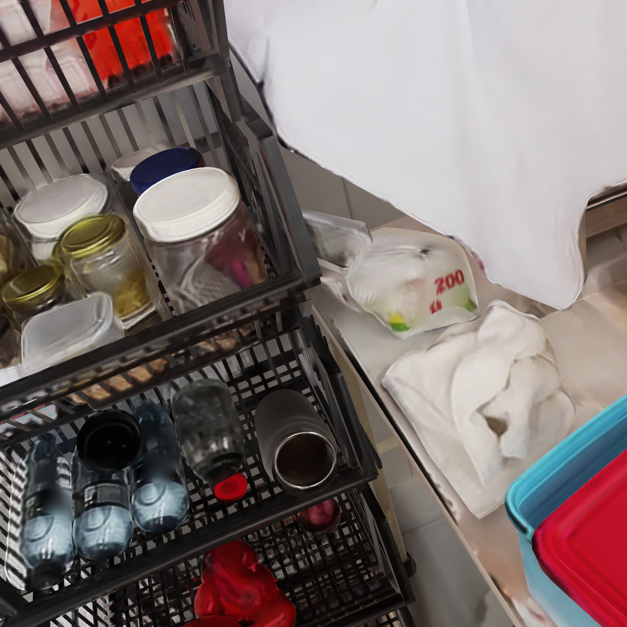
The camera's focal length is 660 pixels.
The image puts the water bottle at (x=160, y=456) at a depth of 76 centimeters.
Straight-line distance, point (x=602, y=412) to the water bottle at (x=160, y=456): 51 centimeters.
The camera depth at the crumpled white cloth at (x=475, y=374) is 52 centimeters.
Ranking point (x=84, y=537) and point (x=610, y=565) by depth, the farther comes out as point (x=84, y=537).
